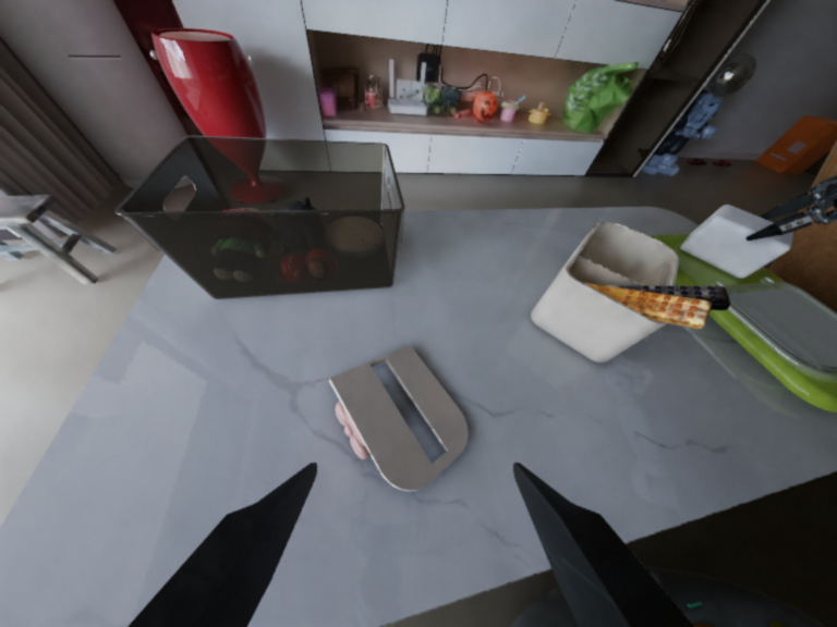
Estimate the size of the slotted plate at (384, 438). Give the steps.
Real span ≈ 14.0 cm
Opposite edges: (357, 366), (440, 473)
Span in pixels = √((440 - 357)² + (473 - 366)²) = 135 px
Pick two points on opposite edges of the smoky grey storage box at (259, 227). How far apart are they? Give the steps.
Real span ≈ 23.7 cm
Opposite edges: (256, 296), (263, 138)
Span in pixels = √((263 - 256)² + (296 - 138)²) = 158 px
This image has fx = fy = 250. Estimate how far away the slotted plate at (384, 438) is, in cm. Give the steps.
Distance from the camera = focal length · real span / span in pixels = 250 · 14.0 / 135 = 25.9 cm
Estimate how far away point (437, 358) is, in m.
0.337
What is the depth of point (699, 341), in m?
0.402
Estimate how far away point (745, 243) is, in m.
0.434
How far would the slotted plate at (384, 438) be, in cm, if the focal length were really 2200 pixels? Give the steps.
Distance from the camera = focal length · real span / span in pixels = 2200 · 14.0 / 135 = 228.1 cm
